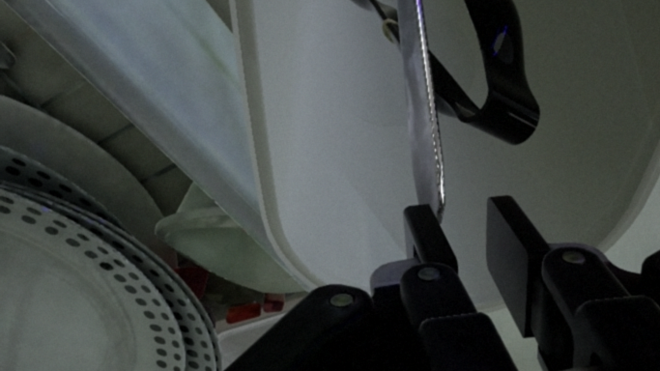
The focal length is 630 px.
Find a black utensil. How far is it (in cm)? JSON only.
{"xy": [485, 7], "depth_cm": 20.6}
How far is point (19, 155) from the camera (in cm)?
31.1
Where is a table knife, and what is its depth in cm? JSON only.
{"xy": [425, 103], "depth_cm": 20.6}
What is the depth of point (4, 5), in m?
0.313
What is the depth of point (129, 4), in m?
0.224
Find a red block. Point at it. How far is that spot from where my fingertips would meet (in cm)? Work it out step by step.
Where the fingertips would meet: pixel (459, 232), depth ≈ 17.4 cm
Red block: pixel (245, 311), depth ≈ 46.9 cm
Forward = object depth - fingertip depth = 46.9 - 17.4 = 29.5 cm
Right of the fingertips ≈ -11.7 cm
Down from the fingertips ≈ 5.7 cm
Distance = √(forward² + right² + down²) = √(29.5² + (-11.7)² + 5.7²) = 32.2 cm
